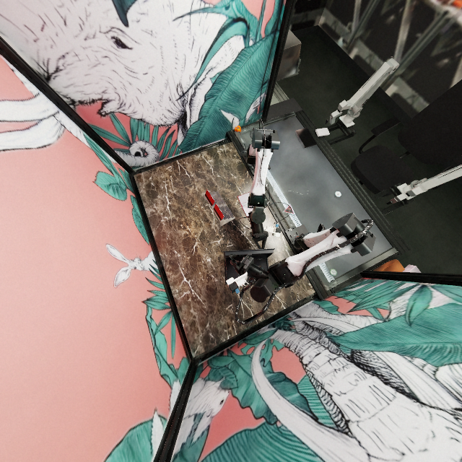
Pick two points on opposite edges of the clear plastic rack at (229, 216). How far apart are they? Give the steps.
Actual size ≈ 21.2 cm
Opposite edges: (212, 191), (228, 222)
Apparent size = √((228 - 212)² + (222 - 191)²) = 35 px
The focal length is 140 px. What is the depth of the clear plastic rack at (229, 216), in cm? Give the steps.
Distance from the camera = focal length × actual size / apparent size = 140 × 21.2 / 35 = 84.8 cm
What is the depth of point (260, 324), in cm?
74.3
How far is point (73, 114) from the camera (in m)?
0.569
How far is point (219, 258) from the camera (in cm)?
76.5
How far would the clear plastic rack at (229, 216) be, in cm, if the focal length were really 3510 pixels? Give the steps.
Distance from the camera = focal length × actual size / apparent size = 3510 × 21.2 / 35 = 2126.1 cm
